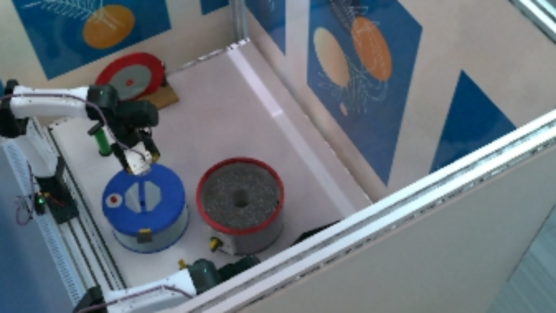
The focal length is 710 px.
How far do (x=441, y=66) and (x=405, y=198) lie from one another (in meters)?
0.534

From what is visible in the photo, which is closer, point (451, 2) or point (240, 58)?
point (451, 2)

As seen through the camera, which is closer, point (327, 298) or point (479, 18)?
point (327, 298)

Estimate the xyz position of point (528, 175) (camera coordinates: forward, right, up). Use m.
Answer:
(1.032, 0.359, -0.027)

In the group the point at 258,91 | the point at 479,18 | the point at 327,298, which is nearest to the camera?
the point at 327,298

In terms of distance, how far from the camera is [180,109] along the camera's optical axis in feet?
7.358

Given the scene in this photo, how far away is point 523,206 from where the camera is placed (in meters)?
1.145

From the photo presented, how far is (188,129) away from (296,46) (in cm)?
42.1

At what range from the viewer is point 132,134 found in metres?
1.767

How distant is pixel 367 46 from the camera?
5.482 feet

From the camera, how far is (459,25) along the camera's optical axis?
130.2 cm

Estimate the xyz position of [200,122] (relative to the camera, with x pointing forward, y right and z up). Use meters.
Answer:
(2.213, -0.241, 0.105)

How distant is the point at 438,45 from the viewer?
139.4 centimetres

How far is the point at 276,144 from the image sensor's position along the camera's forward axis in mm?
2163

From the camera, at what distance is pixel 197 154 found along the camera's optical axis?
2.148 meters

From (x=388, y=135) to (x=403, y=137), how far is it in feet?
0.246

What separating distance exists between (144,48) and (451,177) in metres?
1.485
